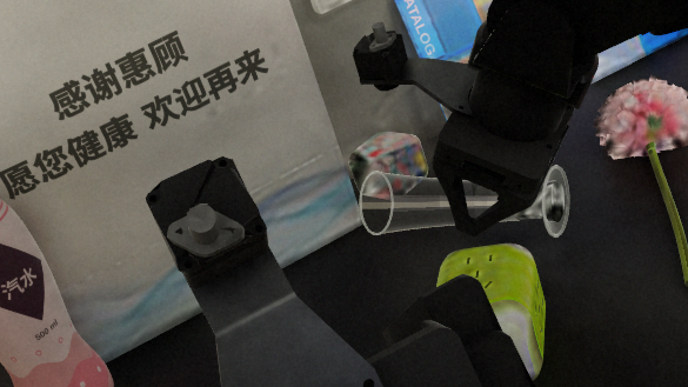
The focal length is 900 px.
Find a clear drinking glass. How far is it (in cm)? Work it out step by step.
Location: (401, 195)
Edges: (401, 175), (408, 229)
Span in the image = √((408 - 401)² + (229 - 175)²) = 54 px
Physical span ≈ 3.9 cm
Depth = focal length · physical span / span in the image = 900 · 3.9 / 54 = 65.0 cm
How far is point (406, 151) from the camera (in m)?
0.712
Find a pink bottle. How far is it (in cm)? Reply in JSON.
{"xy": [44, 355], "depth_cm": 57.0}
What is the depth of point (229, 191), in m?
0.239
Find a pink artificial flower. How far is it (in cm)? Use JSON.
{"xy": [632, 131], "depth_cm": 64.1}
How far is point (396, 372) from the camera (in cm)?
26.4
